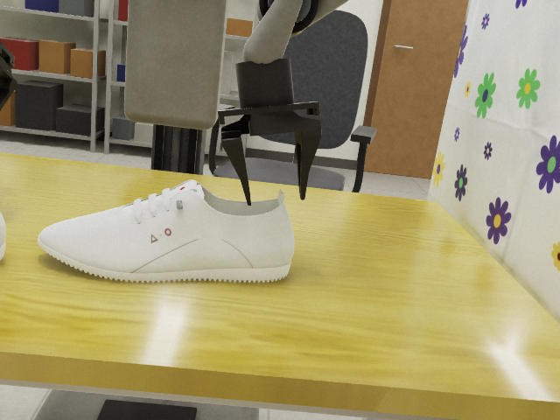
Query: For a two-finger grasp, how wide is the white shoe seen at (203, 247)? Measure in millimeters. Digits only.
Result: 97
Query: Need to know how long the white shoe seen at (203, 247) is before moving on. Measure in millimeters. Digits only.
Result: 258
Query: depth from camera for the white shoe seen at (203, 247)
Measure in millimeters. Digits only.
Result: 585
